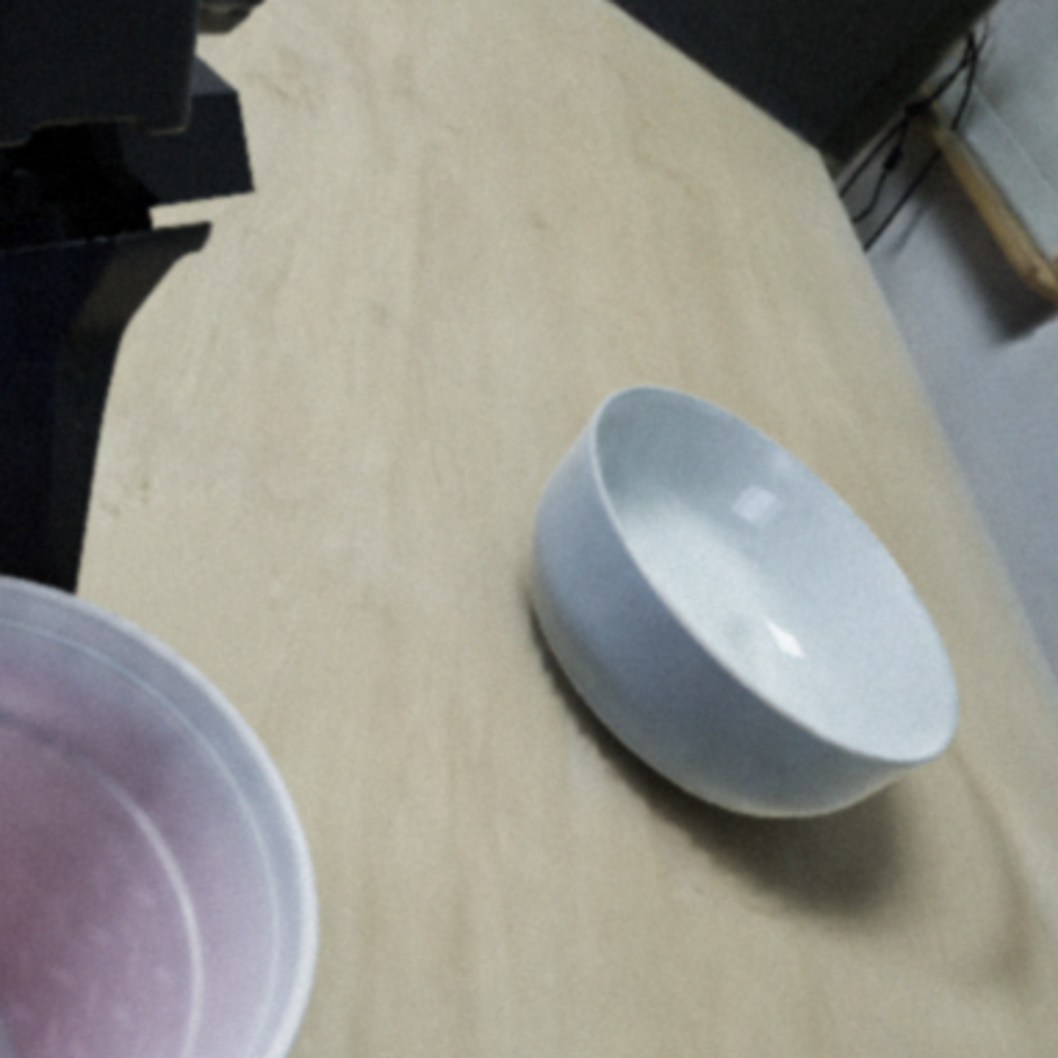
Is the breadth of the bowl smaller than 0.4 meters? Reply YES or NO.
YES
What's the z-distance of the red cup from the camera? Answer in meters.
That's 0.251 meters.
